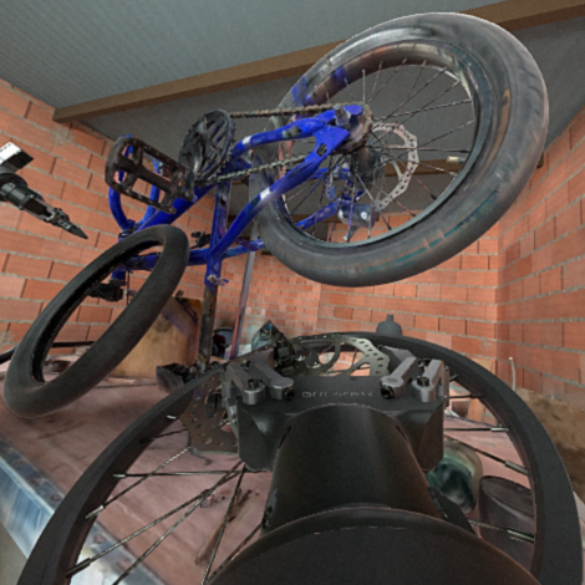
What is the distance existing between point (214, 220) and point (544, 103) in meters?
0.494

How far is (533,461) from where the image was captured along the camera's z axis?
0.122 m

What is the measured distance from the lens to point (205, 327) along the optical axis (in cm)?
47.1

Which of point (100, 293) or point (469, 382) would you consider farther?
point (100, 293)

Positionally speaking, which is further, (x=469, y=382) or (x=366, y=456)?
(x=469, y=382)

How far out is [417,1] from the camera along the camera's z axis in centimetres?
119.0

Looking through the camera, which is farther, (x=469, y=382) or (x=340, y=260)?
(x=340, y=260)

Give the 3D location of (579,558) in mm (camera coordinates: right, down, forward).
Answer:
(102, 93, 86)

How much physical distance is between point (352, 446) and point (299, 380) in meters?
0.071

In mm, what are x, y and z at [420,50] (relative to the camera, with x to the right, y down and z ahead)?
(175, -330, 301)

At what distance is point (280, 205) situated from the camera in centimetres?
40.5

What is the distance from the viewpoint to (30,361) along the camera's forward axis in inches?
19.96

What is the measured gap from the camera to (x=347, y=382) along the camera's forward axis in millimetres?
130

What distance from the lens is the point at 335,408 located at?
0.280ft

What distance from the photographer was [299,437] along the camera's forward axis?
80 millimetres

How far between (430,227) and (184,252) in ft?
1.356

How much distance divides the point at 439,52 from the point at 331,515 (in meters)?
0.461

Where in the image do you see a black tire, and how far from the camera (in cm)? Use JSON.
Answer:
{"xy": [26, 377], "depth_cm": 47.5}
